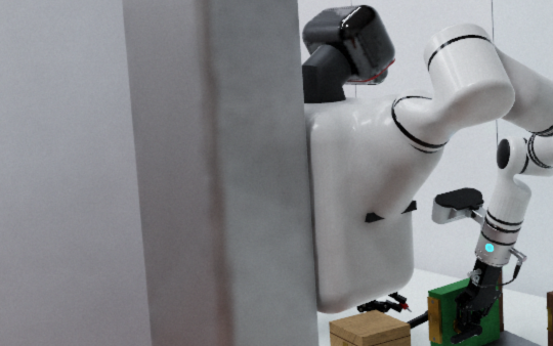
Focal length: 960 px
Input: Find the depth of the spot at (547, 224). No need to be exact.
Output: It's roughly 6 feet from the lens.
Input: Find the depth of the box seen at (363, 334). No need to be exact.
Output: It's roughly 5 feet from the lens.
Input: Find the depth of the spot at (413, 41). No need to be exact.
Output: It's roughly 7 feet from the lens.
